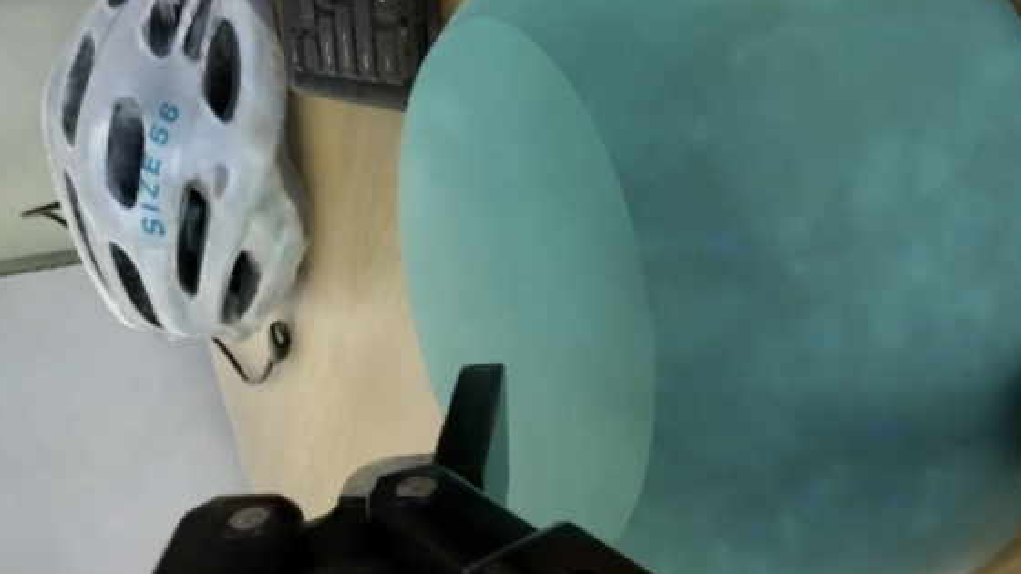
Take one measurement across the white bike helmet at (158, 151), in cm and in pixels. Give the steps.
Physical size ≈ 13.9 cm
Edges: (51, 169), (284, 132)
Size in the image = sqrt((284 - 51)^2 + (169 - 132)^2) = 236 px
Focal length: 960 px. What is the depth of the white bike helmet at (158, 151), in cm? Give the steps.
Depth = focal length * physical size / size in the image = 960 * 13.9 / 236 = 56.5 cm
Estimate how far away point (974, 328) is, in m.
0.150
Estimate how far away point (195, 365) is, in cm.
102.6
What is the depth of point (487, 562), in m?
0.093
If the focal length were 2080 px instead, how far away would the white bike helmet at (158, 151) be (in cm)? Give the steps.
Depth = focal length * physical size / size in the image = 2080 * 13.9 / 236 = 122.5 cm
